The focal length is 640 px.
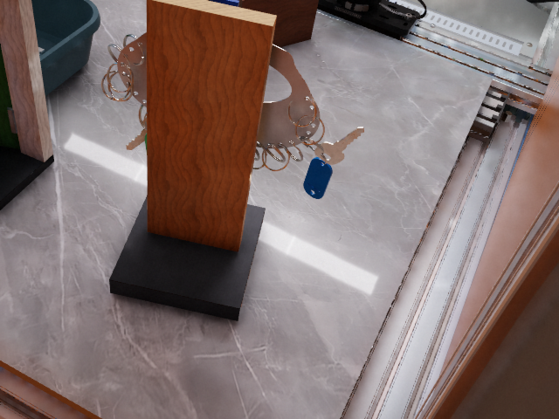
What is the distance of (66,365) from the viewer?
535mm

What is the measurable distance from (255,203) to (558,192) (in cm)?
51.9

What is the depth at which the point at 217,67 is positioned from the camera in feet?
1.556

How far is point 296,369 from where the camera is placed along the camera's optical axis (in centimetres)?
56.4

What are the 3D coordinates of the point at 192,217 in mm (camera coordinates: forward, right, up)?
(594, -80, -8)

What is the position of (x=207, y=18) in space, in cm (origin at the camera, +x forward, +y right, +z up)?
(44.7, -5.0, 13.3)

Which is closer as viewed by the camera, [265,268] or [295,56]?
[265,268]

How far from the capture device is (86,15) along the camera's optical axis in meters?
0.807

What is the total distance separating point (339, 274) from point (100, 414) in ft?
0.859

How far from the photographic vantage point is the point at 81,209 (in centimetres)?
65.5

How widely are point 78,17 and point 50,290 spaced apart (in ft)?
1.300

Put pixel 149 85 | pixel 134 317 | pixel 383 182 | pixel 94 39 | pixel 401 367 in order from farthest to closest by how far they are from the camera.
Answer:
1. pixel 94 39
2. pixel 383 182
3. pixel 401 367
4. pixel 134 317
5. pixel 149 85

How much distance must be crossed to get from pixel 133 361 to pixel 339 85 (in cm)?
49.1

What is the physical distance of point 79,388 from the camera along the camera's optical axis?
523 mm

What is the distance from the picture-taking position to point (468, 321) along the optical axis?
0.593 m

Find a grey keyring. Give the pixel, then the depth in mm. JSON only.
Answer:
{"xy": [289, 121], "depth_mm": 527}

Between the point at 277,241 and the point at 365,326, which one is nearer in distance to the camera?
the point at 365,326

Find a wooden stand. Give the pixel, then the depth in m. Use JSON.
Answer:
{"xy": [203, 165], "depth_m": 0.545}

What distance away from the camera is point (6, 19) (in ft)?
1.847
